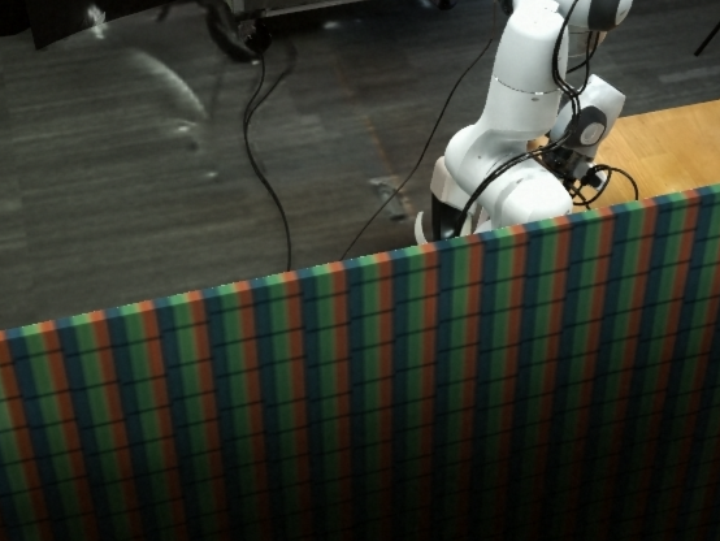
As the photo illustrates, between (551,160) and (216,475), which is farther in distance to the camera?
(551,160)

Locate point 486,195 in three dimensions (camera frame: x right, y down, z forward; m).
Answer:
(0.199, -0.118, 2.531)

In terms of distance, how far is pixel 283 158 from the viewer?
4546mm

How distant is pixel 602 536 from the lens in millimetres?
1729

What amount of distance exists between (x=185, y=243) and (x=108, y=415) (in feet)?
9.48

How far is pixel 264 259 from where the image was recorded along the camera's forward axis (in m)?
4.20

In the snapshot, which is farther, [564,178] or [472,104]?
[472,104]

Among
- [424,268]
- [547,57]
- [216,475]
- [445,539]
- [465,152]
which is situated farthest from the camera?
[465,152]

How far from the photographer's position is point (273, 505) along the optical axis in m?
1.53

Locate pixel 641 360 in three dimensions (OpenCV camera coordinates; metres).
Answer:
(0.270, 0.087, 1.544)

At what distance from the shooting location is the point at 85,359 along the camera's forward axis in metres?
1.33

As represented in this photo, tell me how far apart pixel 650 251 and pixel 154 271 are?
284.8 cm

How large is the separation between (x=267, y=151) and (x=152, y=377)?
10.602ft

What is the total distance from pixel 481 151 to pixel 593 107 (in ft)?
1.09

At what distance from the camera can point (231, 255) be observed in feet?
13.84

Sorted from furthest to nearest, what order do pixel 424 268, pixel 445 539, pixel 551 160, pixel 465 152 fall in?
pixel 551 160, pixel 465 152, pixel 445 539, pixel 424 268

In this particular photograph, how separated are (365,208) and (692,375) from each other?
2.80 metres

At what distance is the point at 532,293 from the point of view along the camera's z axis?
56.49 inches

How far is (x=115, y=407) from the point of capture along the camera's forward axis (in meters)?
1.38

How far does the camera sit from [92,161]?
4557 millimetres

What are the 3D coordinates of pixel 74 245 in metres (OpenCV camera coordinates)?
(-0.754, -0.067, 4.269)

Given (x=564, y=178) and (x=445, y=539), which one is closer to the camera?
(x=445, y=539)

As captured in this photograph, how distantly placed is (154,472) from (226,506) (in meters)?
0.10
